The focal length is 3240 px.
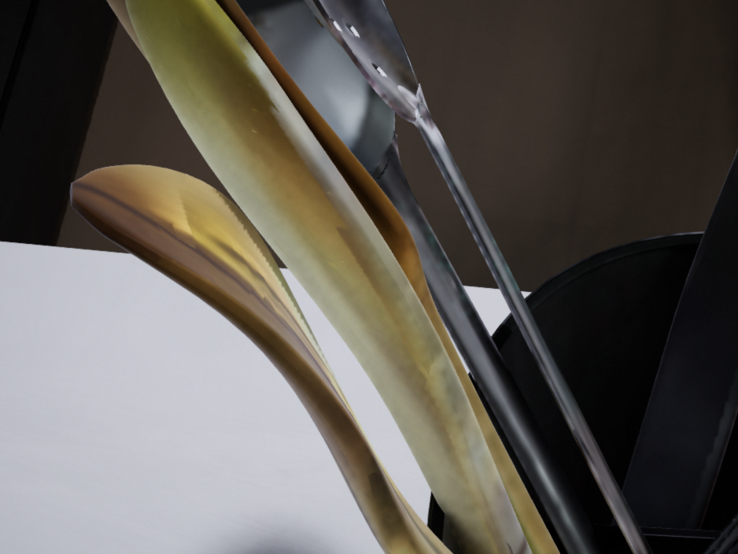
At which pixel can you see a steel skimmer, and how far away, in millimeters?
(395, 84), 674 millimeters

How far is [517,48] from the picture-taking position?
2334 mm

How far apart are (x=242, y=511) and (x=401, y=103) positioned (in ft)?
0.748

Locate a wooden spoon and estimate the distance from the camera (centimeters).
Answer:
(158, 233), 55.0 centimeters

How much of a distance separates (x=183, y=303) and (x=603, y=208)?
1.322 m

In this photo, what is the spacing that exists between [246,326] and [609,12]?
6.022 feet

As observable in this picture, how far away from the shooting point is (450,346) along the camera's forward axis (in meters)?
0.636

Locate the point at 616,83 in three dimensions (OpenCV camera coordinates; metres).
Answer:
(0.176, -0.138, 2.306)

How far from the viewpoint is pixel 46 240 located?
214.9cm

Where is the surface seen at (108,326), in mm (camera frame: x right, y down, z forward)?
(-73, 14, 911)

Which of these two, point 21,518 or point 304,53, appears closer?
point 304,53

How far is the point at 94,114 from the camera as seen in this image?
2298 mm

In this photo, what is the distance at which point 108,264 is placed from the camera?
928mm

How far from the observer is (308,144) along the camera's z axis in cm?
57.1

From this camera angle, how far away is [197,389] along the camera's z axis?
2.933 feet

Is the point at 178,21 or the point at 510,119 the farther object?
the point at 510,119

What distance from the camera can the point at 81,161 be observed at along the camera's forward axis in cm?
226.5

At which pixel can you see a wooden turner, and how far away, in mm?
[206, 66], 575 mm

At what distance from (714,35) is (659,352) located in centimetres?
159.9
